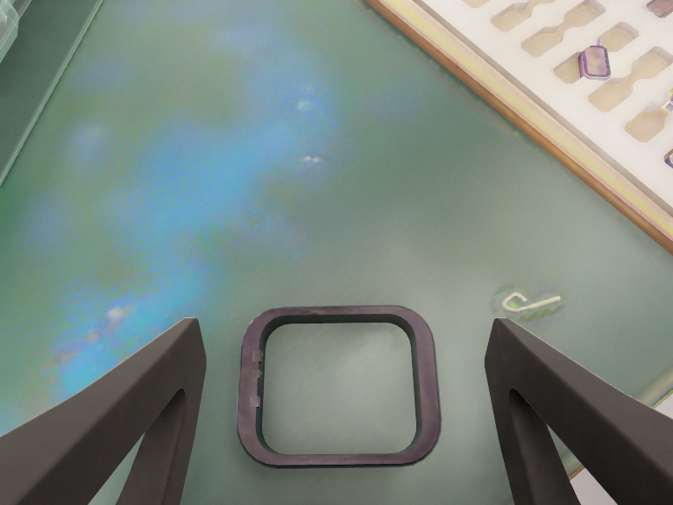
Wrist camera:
From where the picture was taken, the thin bent strip located at (522,309) is about 13.2 cm away.
In this photo, of point (598,429) and point (583,49), the one closer to the camera is point (598,429).
Point (245,378) is at a depth of 11.7 cm.
Looking at point (150,492) and point (642,109), what sits nearer the lens is point (150,492).
Point (536,83) lies at roughly 15.4 cm from the camera.
The scene depth at point (671,130) is 14.6 cm.
